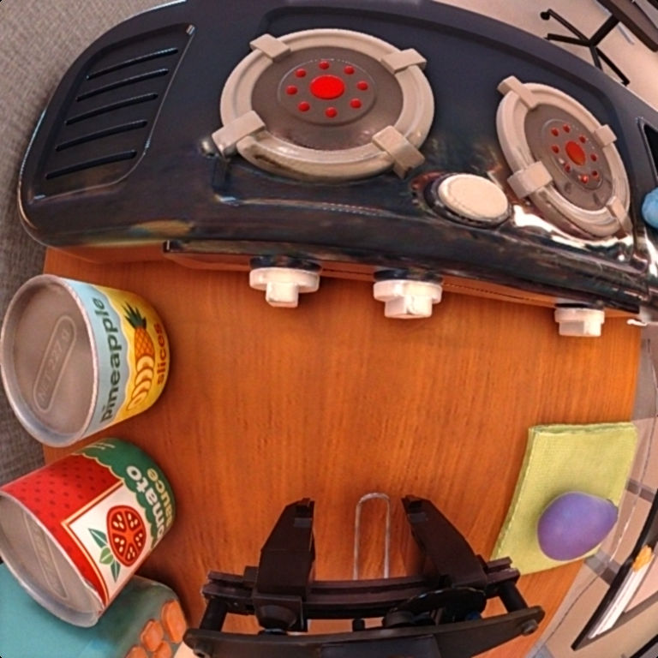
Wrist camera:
When the purple toy eggplant at x=580, y=511 and the point at x=537, y=513 are compared by distance to the camera, the closer is the purple toy eggplant at x=580, y=511.
Measured in 3D, the distance from the tomato sauce can at x=116, y=513 to the purple toy eggplant at x=580, y=511 is 21 centimeters.
The tomato sauce can at x=116, y=513 lies at roughly 9 centimeters from the camera.
